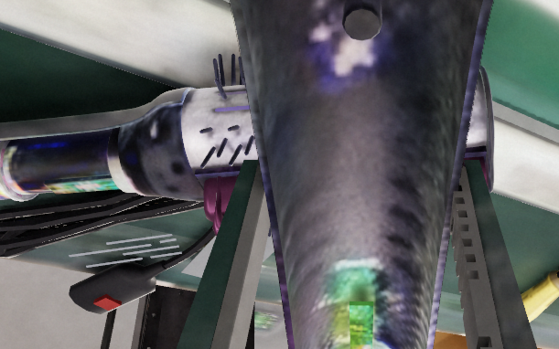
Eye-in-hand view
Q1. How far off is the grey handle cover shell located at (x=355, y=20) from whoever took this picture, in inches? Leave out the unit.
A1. 4.2

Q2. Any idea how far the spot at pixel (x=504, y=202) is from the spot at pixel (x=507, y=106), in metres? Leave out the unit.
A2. 0.091

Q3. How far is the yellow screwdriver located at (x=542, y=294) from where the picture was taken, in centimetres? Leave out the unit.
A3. 46.7

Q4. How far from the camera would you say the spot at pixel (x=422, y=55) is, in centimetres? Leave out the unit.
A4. 11.4

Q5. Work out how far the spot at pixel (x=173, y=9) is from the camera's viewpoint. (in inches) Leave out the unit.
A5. 9.8

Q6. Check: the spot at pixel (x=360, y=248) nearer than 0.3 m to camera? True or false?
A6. True

